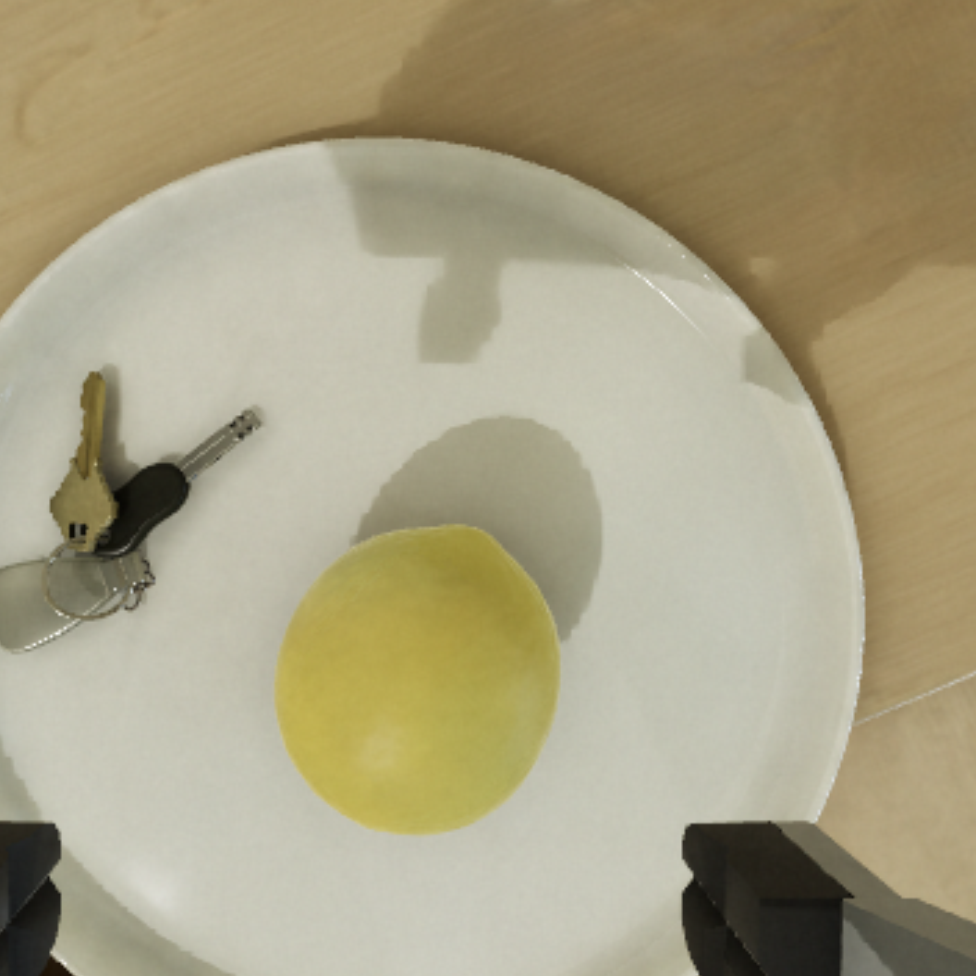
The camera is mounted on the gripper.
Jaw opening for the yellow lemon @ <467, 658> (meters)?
~0.065 meters
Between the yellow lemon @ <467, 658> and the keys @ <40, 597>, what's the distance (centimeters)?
~13.5 centimeters
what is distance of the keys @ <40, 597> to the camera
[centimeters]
~19.4 centimeters
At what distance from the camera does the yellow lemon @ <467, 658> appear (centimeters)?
~13.7 centimeters
